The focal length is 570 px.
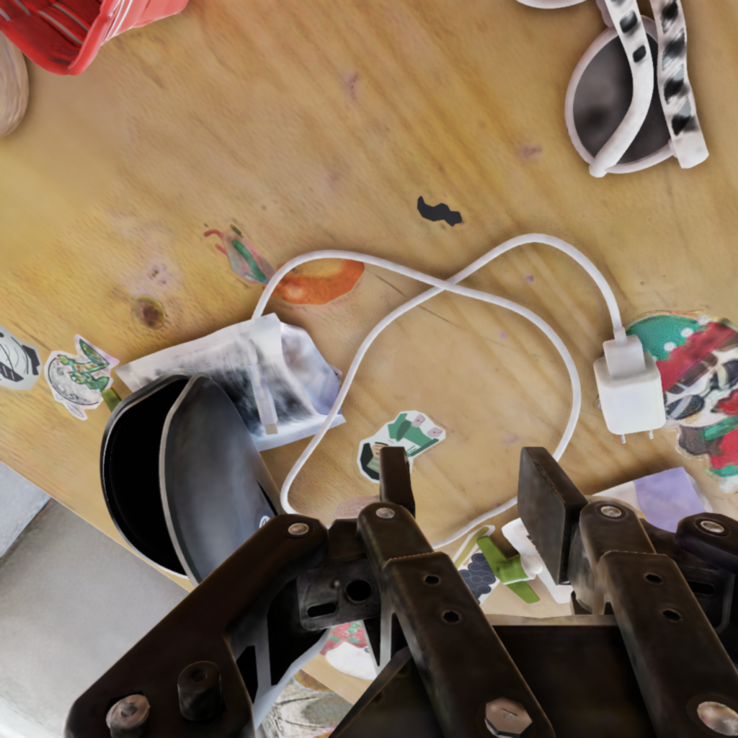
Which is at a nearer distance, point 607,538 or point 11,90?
point 607,538

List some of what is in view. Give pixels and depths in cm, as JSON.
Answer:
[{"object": "sunglasses", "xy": [652, 122], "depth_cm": 21.6}, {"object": "white phone charger", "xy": [629, 375], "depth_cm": 26.0}, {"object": "white charger cable", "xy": [574, 418], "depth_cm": 27.7}]

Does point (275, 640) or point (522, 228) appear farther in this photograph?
point (522, 228)

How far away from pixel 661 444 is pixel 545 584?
12.7 centimetres

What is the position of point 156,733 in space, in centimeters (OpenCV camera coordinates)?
(-2.6, 4.5, 7.1)

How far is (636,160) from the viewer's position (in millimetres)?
223

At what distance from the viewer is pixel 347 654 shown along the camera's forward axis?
470 millimetres

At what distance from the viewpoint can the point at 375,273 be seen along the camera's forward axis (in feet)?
0.891

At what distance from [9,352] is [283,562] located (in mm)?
302

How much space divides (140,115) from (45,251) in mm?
95

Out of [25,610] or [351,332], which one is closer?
[351,332]

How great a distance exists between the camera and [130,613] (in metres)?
1.205

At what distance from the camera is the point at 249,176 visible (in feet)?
0.831

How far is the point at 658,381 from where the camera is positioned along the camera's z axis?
0.836 ft

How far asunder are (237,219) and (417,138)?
0.297ft

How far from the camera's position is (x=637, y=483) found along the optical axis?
0.309 meters

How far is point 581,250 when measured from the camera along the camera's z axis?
9.89 inches

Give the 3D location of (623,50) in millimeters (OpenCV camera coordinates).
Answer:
(92, -115, 206)
